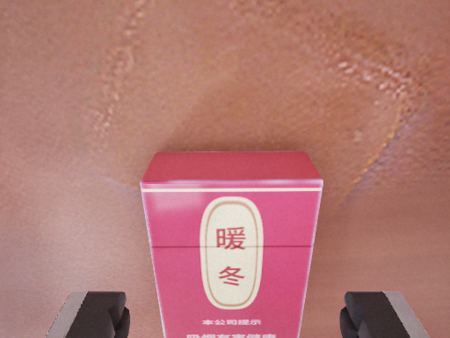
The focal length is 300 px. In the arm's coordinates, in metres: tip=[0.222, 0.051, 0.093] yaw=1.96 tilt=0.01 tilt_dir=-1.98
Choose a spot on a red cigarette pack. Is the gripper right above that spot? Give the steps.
Red cigarette pack: at (250, 227)
Where the gripper would land: (233, 270)
Offset right in the image ~ 0.004 m
Offset up in the image ~ 0.019 m
Image right, in the arm's axes = (cos(yaw), sin(yaw)) = (cos(1.96), sin(1.96)) = (-0.379, 0.925)
Image up, in the arm's axes = (-sin(yaw), cos(yaw)) = (-0.925, -0.379)
Move = offset right * image right + offset up * image up = 0.004 * (-0.379, 0.925) + 0.019 * (-0.925, -0.379) = (-0.019, -0.004) m
Target = tip + move = (0.222, 0.051) + (-0.019, -0.004) = (0.203, 0.047) m
Distance to move = sqrt((-0.019)**2 + (-0.004)**2) = 0.019 m
Lined up (within 0.02 m)? 0.019 < 0.02, so yes
